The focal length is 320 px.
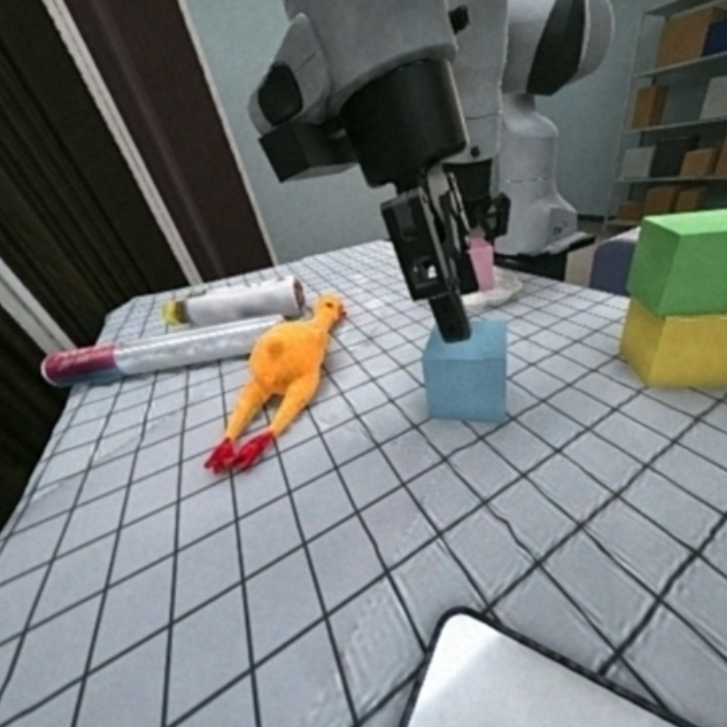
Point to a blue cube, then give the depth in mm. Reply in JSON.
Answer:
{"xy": [477, 390], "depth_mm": 254}

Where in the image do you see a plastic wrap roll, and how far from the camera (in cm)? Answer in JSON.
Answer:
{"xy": [112, 353], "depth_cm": 49.5}

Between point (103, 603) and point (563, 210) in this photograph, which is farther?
point (563, 210)

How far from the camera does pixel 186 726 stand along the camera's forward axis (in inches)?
6.84

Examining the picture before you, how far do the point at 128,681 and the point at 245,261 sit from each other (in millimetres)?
1443

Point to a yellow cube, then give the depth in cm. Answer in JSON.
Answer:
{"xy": [702, 365], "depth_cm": 22.1}

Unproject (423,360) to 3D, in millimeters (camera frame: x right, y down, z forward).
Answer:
(59, -4, 259)

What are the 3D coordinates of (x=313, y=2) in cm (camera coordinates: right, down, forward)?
(-1.9, -17.8, 15.7)

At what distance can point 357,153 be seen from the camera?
0.20 metres

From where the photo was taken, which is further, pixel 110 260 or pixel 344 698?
pixel 110 260

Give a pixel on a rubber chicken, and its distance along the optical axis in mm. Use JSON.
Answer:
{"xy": [287, 366], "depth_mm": 349}

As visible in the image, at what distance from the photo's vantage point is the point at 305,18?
0.16 meters

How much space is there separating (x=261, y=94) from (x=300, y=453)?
26.1 centimetres

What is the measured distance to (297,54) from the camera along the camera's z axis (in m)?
0.18

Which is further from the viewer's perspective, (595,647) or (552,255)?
(552,255)

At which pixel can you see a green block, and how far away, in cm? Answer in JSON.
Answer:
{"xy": [726, 271], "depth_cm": 18.5}

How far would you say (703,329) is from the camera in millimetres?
206

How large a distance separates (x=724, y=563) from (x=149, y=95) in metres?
1.54

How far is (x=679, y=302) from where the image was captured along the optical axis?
208mm

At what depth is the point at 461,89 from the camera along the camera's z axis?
0.33m

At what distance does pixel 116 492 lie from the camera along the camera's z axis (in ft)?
1.06

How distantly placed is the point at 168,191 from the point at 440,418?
122.1cm
